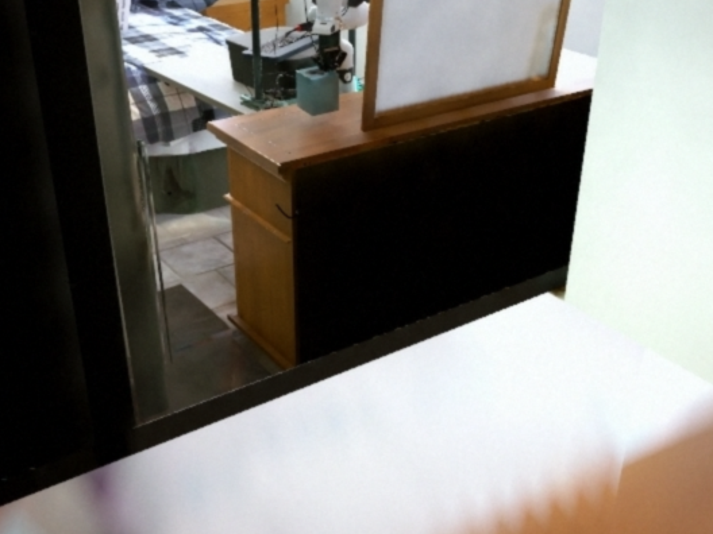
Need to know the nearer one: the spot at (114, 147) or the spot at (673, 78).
the spot at (114, 147)
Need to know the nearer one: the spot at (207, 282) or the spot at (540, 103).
the spot at (540, 103)
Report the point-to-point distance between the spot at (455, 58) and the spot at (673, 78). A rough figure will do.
about 0.7 meters
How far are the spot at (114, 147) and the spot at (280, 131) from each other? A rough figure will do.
about 0.7 meters
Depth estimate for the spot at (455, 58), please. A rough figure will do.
about 3.2 meters
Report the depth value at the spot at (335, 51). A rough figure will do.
about 3.1 meters
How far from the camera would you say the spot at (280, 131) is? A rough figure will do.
about 3.1 meters
